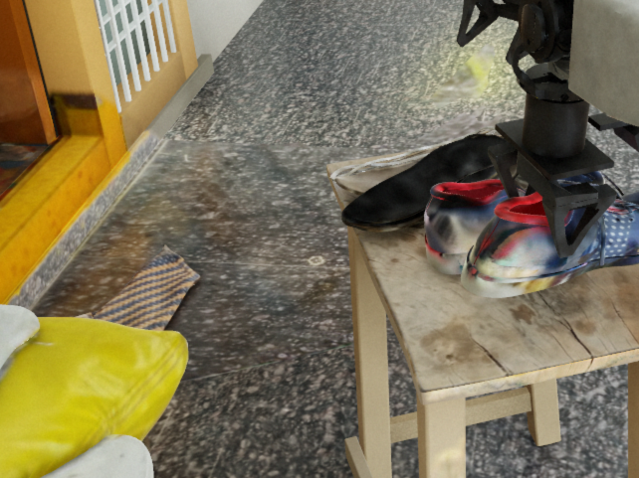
1. What is the depth value of the blue sneaker at (615, 237)?
[A] 3.2 ft
[B] 1.7 ft
A
2. distance the surface at (403, 314) and the blue sneaker at (615, 237)
[A] 0.5 ft
[B] 1.2 ft
[C] 2.0 ft
[D] 0.7 ft
D
3. If you stretched a string from the surface at (247, 437) straight to the surface at (80, 178), how long would it be?
[A] 1.7 ft
[B] 2.7 ft
[C] 4.4 ft
B
4. what depth is the surface at (434, 360) at
[A] 2.0 ft
[B] 3.3 ft
B
